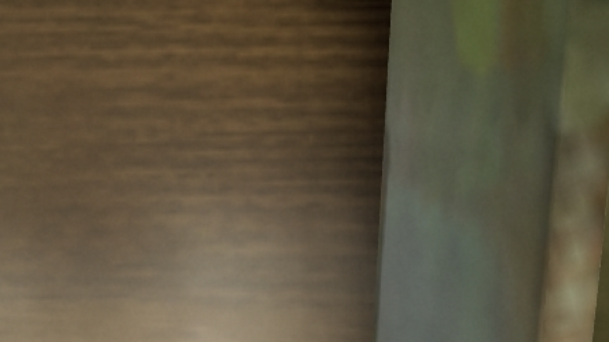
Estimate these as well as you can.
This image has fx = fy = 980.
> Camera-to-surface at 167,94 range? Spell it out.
One hundred ninety-eight millimetres
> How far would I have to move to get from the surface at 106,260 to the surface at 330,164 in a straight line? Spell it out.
Fifty millimetres
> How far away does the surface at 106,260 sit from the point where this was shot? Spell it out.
Two hundred one millimetres
